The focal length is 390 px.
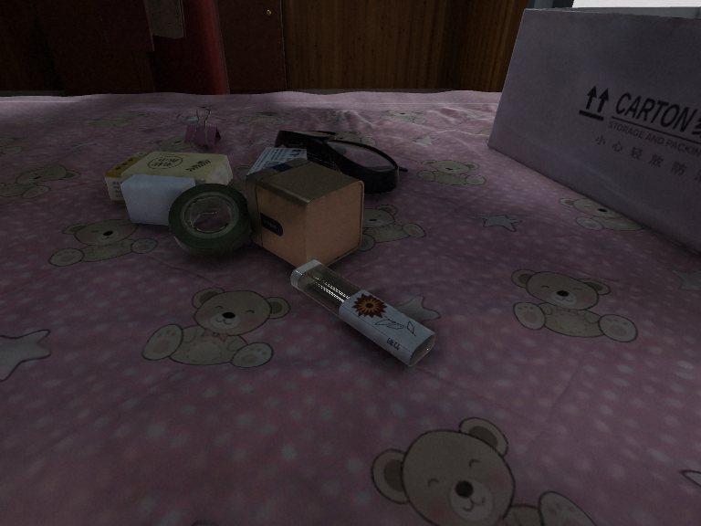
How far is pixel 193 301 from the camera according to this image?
206mm

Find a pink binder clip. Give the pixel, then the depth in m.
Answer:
(200,131), 0.406 m

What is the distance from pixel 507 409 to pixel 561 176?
0.258 metres

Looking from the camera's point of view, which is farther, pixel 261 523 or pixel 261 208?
pixel 261 208

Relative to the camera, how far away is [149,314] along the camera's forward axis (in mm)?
199

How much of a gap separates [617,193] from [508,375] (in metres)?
0.210

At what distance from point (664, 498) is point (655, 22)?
0.277m

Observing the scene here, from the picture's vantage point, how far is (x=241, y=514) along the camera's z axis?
4.82 inches

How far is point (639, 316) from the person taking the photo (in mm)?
205

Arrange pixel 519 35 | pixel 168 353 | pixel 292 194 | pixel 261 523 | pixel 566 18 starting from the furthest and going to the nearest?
pixel 519 35 → pixel 566 18 → pixel 292 194 → pixel 168 353 → pixel 261 523

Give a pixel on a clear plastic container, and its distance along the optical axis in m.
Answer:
(410,348), 0.167 m

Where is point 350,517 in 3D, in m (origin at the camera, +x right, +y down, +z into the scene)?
(0.000, 0.079, 0.123)

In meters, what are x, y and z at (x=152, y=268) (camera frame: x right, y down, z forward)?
(-0.116, 0.003, 0.232)

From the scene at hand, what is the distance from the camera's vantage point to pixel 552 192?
332mm

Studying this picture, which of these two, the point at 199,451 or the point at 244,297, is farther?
the point at 244,297

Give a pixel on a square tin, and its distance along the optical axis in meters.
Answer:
(317, 216), 0.210 meters

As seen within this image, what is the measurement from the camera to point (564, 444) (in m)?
0.146

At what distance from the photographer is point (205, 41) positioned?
646 millimetres

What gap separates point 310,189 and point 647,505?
0.187 meters

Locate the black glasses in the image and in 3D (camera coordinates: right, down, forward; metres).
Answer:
(381,177), at (0.025, -0.068, 0.312)

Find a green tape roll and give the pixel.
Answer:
(223,200)

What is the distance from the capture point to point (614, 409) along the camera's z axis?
15.9cm
